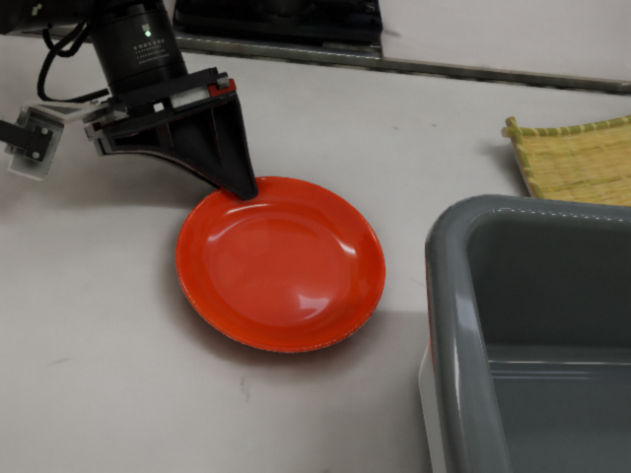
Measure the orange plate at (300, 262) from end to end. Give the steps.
Physical size ≈ 15.3 cm
Opposite edges: (175, 264), (385, 264)
Size in pixels = 385 - 175 = 210 px
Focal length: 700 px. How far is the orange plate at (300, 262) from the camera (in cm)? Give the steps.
Distance from the camera = focal length · physical size / size in pixels = 700 · 15.3 / 210 = 51.0 cm
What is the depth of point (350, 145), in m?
0.628
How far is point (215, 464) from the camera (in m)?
0.441
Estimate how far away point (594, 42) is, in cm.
77.1
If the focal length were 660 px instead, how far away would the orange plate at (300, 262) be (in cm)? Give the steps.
Distance from the camera = focal length · physical size / size in pixels = 660 · 15.3 / 210 = 48.1 cm
